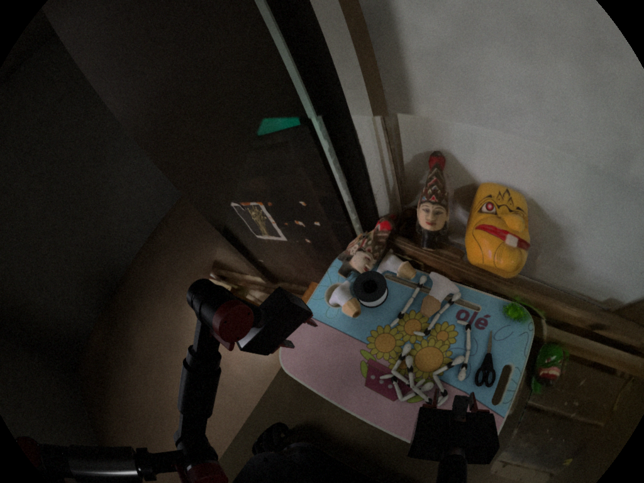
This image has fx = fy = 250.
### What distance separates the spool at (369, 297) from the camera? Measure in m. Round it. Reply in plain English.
Its depth is about 0.60 m.

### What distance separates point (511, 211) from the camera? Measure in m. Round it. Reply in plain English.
Its depth is about 0.44 m.

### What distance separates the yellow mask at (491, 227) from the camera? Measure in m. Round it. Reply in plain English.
Its depth is about 0.46 m.

